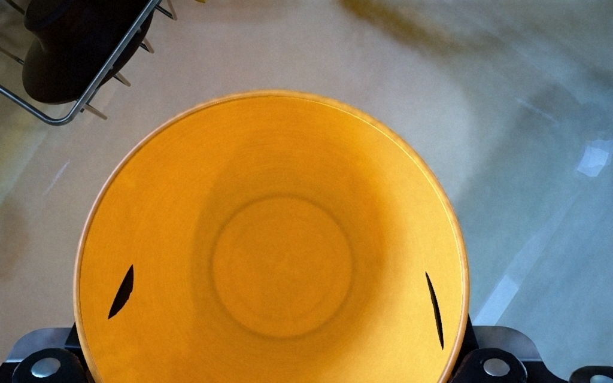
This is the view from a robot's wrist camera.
Query: Tell me the sideways distance I'd have to cover to line up with the wire sink caddy at pixel (88,93). Tell me briefly.
Result: Estimate: 9.6cm left.
Query: How far must you still advance to be level with the wire sink caddy at pixel (88,93)? Tell me briefly.
Result: The wire sink caddy at pixel (88,93) is 16.0cm ahead.
